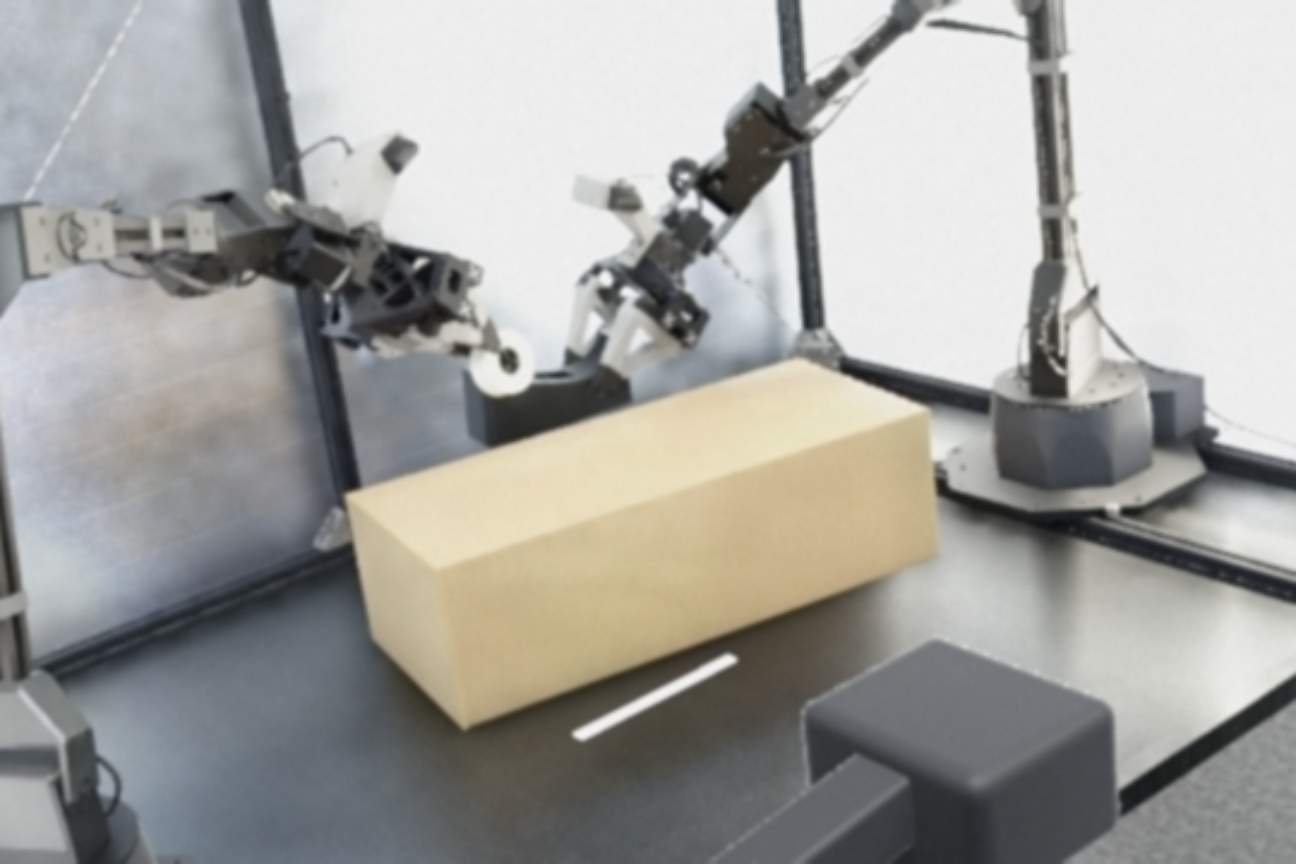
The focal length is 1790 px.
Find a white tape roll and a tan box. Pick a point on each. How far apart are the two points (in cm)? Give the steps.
White tape roll: pixel (519, 366), depth ≈ 143.1 cm
Tan box: pixel (591, 543), depth ≈ 129.8 cm
Gap in the image plane ≈ 14.4 cm
Depth gap = 143.1 − 129.8 = 13.3 cm
Straight-line distance = √(gap in the image plane² + depth gap²) = √(14.4² + 13.3²) = 19.6 cm
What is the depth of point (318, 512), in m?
1.621
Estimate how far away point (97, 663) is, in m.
1.477
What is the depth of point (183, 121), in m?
1.469
